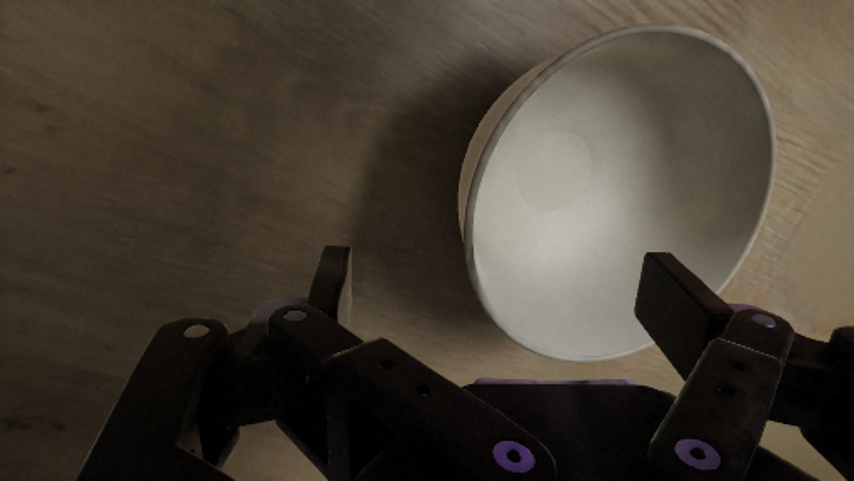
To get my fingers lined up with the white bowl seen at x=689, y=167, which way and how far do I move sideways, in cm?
right by 11.8 centimetres

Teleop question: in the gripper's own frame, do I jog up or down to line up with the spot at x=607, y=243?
down

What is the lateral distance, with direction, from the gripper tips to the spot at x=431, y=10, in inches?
left by 0.6 inches

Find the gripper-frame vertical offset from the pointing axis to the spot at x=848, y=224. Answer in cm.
down by 6.2 centimetres

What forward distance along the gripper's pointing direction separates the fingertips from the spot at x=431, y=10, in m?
0.114 metres

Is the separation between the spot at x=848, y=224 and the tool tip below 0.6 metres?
yep

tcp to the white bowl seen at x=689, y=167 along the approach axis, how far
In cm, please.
11.2 centimetres

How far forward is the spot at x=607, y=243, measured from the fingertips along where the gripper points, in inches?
4.8 inches

